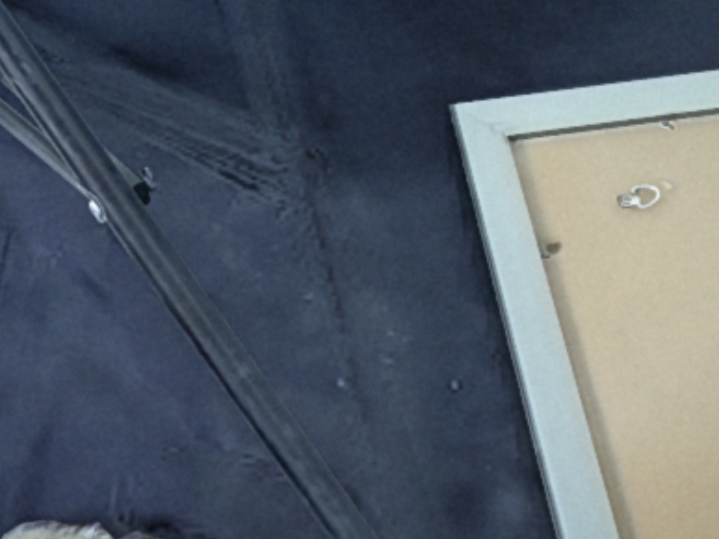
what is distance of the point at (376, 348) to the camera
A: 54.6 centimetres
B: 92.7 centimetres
A
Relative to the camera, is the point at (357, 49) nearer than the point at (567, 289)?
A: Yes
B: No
B
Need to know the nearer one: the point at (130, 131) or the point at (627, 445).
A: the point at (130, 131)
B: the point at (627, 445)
B
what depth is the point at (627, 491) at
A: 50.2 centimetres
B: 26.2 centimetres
A
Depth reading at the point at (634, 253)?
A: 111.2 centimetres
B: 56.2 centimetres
B
